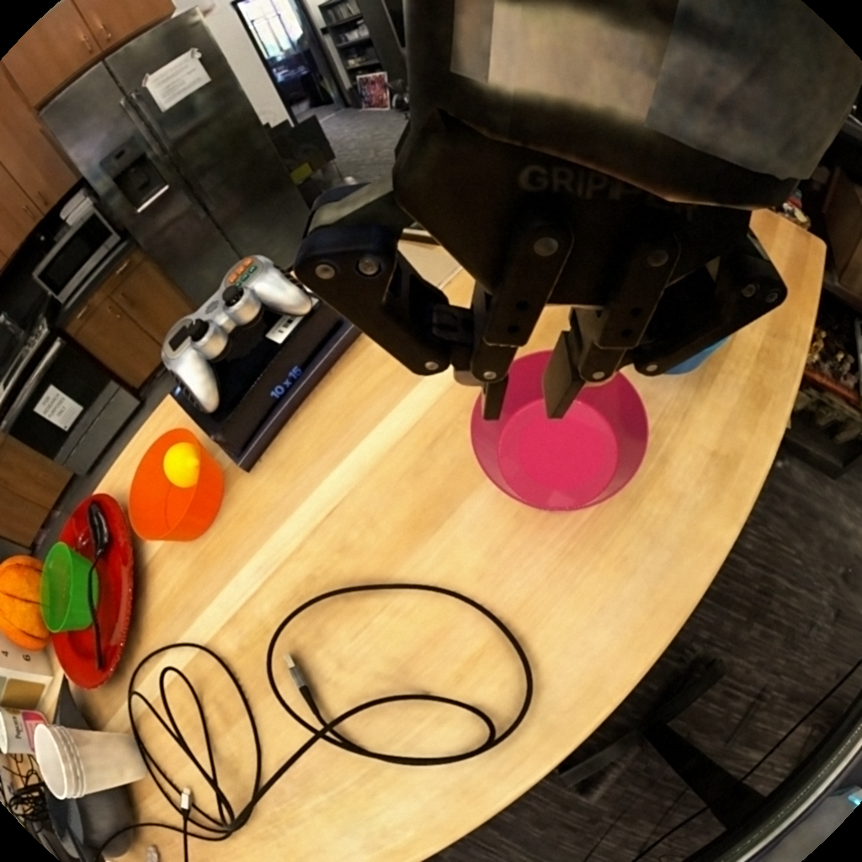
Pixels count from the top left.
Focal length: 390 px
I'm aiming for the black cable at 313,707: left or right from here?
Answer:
Left, judging by the image.
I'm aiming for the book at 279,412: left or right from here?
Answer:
Left, judging by the image.
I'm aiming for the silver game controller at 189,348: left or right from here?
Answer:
Left, judging by the image.
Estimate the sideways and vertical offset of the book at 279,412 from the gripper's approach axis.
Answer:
Move the gripper 7.5 inches to the left and 2.9 inches up.
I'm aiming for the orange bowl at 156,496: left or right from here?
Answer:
Left, judging by the image.
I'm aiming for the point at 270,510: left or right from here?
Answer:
Left, judging by the image.
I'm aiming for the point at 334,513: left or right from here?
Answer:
Left, judging by the image.
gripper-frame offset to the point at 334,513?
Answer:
The TCP reaches the point at 334,513 after a tool-frame translation of 4.9 inches to the left, 0.8 inches down and 6.3 inches forward.
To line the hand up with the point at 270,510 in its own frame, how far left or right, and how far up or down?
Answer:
To center the point at 270,510 on the tool axis, the gripper moves 7.5 inches to the left and 0.7 inches down.
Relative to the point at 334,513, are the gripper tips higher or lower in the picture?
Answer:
The gripper tips are higher in the picture.
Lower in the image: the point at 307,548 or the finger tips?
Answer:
In the image, the point at 307,548 appears lower than the finger tips.
